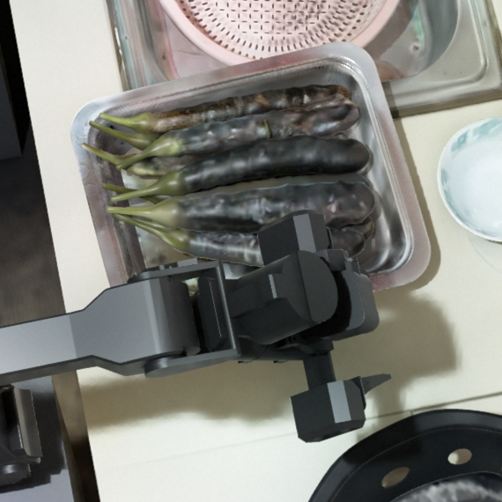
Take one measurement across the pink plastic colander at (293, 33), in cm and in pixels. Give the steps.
True size: about 20.8 cm
Edge pixels: (181, 33), (379, 33)
Size in the image = 379 - 181 = 198 px
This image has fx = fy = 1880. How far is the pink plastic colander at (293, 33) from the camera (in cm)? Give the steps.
Depth = focal length * true size / size in the image = 1880 * 20.8 / 198 = 197.5 cm
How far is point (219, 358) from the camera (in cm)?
143.1
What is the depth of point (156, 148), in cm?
186.5
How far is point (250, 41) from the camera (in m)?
2.081
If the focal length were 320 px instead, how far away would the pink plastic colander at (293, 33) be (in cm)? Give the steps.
Depth = focal length * true size / size in the image = 320 * 20.8 / 198 = 33.6 cm
